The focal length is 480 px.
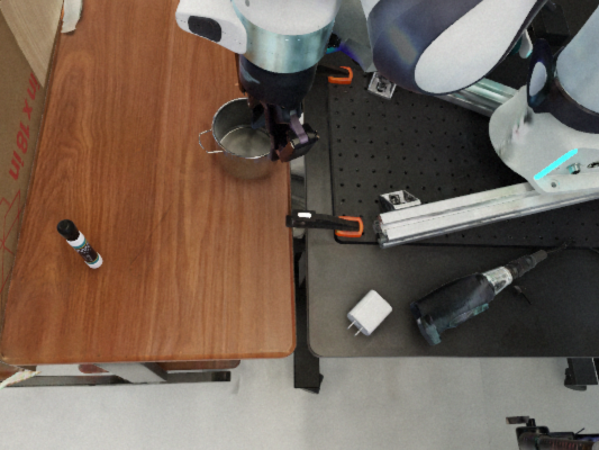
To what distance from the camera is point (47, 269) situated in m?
0.61

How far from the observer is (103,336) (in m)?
0.59

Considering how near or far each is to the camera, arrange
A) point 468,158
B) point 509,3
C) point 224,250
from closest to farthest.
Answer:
point 509,3, point 224,250, point 468,158

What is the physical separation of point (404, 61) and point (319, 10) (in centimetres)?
9.5

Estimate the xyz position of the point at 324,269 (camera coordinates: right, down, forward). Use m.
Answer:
(0.034, 0.062, 0.674)

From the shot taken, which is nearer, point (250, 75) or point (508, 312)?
point (250, 75)

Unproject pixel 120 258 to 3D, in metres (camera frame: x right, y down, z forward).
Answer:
(-0.229, 0.043, 0.624)

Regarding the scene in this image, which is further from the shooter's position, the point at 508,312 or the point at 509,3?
the point at 508,312

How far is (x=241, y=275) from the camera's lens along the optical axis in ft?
2.09

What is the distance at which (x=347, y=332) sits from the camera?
0.64 m

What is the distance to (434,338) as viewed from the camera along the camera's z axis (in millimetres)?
614

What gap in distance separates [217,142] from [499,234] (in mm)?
433

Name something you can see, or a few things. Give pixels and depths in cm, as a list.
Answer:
- white charger (370, 304): 63.8 cm

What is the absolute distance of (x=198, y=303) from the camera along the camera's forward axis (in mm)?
615

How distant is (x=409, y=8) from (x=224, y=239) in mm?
426

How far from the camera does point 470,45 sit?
297 mm

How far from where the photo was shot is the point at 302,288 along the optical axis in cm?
135.2

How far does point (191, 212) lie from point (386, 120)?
0.34m
